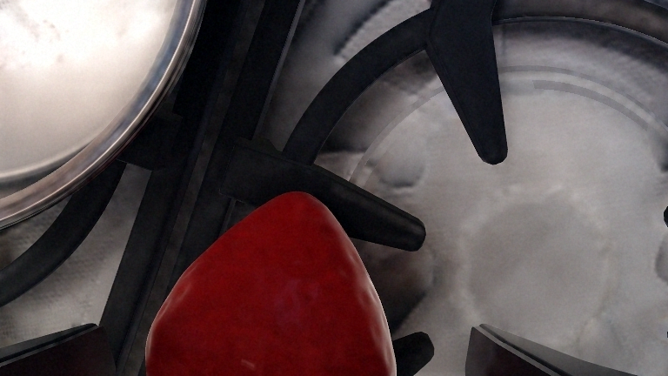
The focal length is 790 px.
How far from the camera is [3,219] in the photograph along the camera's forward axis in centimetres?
11.4

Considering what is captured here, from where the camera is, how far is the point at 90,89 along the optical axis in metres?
0.14

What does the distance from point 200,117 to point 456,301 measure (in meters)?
0.06

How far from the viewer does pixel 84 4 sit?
0.14 m

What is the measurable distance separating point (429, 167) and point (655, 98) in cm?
5.0

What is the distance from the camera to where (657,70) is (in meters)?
0.16

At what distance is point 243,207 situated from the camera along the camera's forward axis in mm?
165

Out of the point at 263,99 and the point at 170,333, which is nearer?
the point at 170,333

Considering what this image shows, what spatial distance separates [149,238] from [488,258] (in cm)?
6.7

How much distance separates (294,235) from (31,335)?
0.07 meters

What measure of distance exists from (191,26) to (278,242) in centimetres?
3.5

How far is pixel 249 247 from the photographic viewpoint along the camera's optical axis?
0.12 m

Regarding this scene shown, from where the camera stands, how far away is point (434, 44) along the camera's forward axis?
0.469 feet

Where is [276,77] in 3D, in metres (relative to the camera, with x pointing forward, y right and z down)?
(0.157, -0.011, -0.022)

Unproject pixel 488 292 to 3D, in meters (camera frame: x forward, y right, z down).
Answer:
(0.159, 0.031, 0.021)

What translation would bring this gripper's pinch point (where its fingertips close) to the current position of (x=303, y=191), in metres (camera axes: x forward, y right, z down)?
(0.014, 0.002, -0.025)

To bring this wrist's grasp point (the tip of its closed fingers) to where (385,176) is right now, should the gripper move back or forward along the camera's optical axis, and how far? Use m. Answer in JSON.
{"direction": "forward", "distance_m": 0.030}

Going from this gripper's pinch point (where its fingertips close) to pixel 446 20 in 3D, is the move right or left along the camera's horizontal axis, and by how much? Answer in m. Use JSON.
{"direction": "right", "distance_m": 0.028}

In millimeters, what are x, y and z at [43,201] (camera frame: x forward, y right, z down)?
(114, -42, 2)

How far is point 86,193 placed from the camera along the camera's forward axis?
0.483 feet

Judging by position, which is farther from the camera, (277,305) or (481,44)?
(481,44)

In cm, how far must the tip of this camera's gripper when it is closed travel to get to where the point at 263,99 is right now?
4.9

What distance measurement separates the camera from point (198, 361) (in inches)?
4.41

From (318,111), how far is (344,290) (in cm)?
4.1

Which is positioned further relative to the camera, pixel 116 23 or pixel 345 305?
pixel 116 23
